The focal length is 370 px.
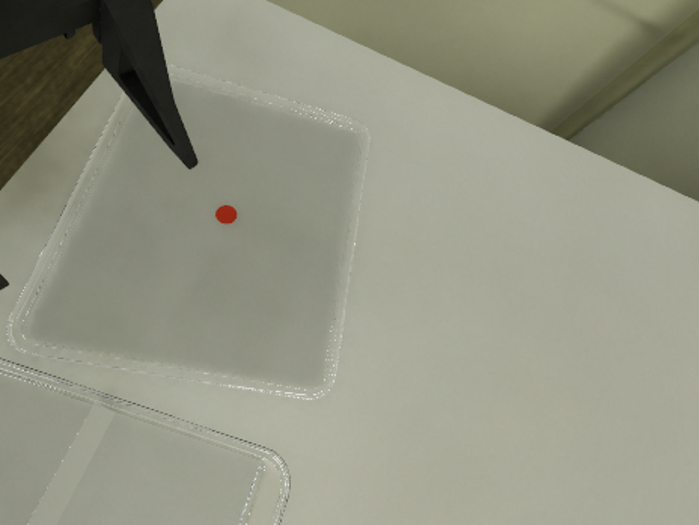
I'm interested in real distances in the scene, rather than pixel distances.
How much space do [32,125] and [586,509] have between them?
1.49 m

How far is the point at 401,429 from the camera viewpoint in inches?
13.06

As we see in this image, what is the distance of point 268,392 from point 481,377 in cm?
20.2

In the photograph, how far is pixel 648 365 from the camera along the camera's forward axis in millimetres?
424

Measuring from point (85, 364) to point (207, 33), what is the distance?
36.4cm

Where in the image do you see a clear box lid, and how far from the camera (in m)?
[279, 248], 0.352 m

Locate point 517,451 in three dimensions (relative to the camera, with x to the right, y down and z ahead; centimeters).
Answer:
(15.4, 17.2, 35.3)

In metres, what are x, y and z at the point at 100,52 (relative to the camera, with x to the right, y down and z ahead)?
(-0.831, -0.703, 1.192)

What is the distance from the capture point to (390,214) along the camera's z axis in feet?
1.31

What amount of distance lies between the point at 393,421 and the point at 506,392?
0.12 m

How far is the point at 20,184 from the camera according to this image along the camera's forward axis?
310 millimetres

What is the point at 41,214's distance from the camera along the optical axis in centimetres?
30.7

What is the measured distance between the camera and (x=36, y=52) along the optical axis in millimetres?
1134

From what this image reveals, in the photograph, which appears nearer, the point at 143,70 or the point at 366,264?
the point at 143,70

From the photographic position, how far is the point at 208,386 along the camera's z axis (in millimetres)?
301

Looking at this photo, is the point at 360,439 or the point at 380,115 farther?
the point at 380,115

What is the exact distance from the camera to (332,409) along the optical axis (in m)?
0.32

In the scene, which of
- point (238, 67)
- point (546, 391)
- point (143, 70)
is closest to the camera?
point (143, 70)
